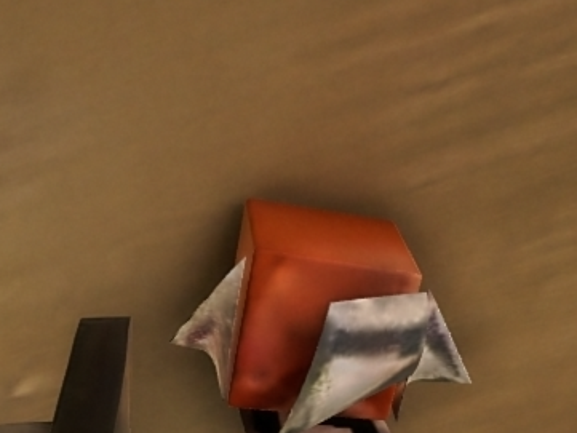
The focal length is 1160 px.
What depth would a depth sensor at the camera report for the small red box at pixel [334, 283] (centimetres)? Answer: 18.8 centimeters
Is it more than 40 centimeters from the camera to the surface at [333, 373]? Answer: nope
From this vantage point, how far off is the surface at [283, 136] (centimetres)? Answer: 20.9 centimeters
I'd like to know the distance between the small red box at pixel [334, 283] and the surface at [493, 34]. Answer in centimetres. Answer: 5.4 centimeters
